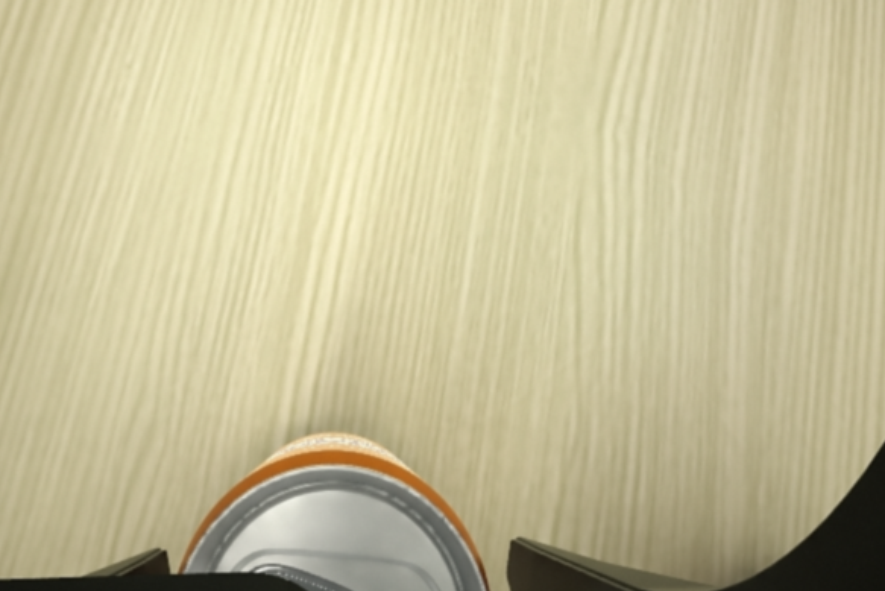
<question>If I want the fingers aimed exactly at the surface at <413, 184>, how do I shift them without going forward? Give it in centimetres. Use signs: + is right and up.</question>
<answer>(+2.9, +4.2)</answer>
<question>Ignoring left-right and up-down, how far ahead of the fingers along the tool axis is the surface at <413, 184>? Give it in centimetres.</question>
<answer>11.8</answer>
